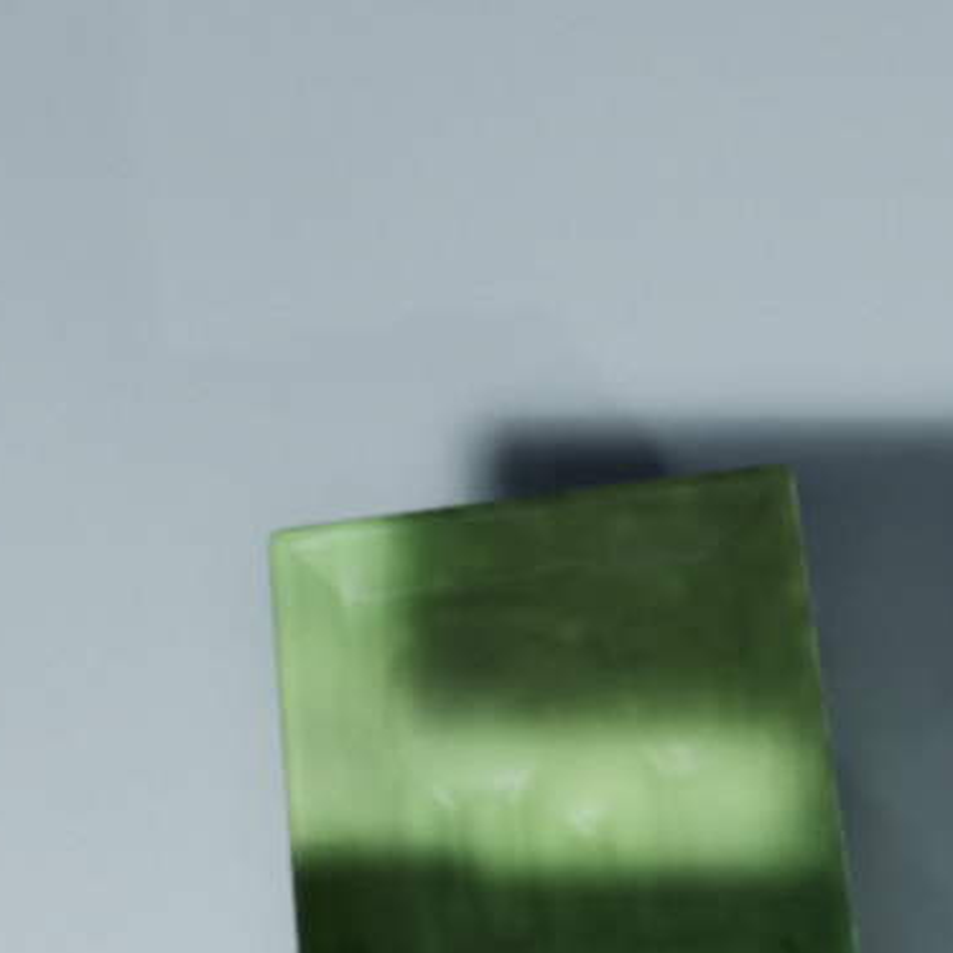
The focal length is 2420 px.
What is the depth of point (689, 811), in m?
0.238
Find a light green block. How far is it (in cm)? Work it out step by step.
Pixel: (513, 877)
Edges: (288, 823), (830, 750)
Size in the image = sqrt((830 - 288)^2 + (823 - 750)^2) = 547 px
Physical size ≈ 5.4 cm
Depth = focal length * physical size / size in the image = 2420 * 5.4 / 547 = 23.9 cm
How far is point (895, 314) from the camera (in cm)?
30.2
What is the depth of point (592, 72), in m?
0.317
